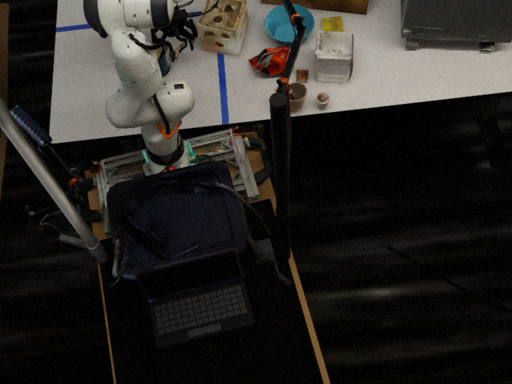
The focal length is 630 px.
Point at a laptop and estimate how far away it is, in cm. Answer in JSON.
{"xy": [206, 297], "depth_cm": 173.8}
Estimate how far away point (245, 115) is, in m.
2.195
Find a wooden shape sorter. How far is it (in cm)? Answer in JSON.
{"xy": [230, 23], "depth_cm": 220.6}
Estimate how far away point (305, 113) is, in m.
2.184
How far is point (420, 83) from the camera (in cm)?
221.1
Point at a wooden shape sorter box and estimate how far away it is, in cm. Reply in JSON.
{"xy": [235, 40], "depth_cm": 223.0}
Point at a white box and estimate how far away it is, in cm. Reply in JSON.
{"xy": [336, 67], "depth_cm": 215.8}
